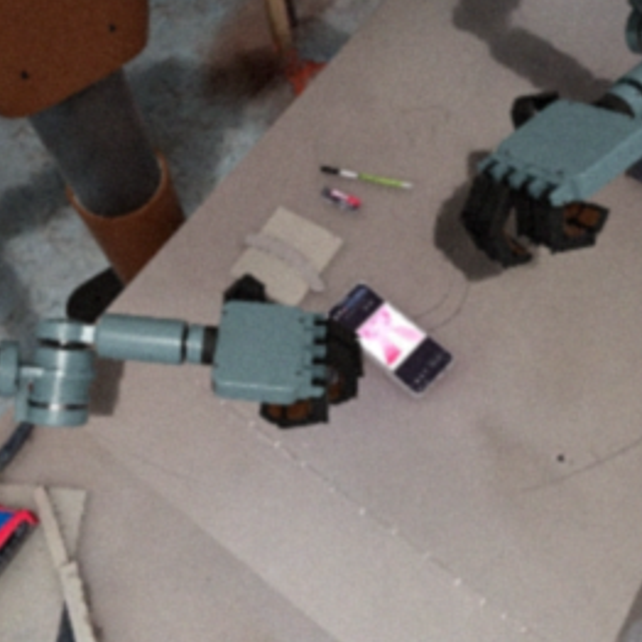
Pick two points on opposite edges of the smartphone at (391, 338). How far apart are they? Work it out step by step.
Physical size ≈ 16.0 cm
Edge pixels: (343, 296), (437, 379)
Apparent size = √((437 − 343)² + (379 − 296)²) = 125 px
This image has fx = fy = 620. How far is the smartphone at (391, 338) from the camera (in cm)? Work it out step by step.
Depth = focal length × physical size ÷ apparent size = 620 × 16.0 ÷ 125 = 79.4 cm
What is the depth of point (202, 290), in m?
0.86
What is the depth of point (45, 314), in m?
1.82
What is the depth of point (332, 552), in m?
0.70
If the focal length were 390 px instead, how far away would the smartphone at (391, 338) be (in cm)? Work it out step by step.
Depth = focal length × physical size ÷ apparent size = 390 × 16.0 ÷ 125 = 49.9 cm
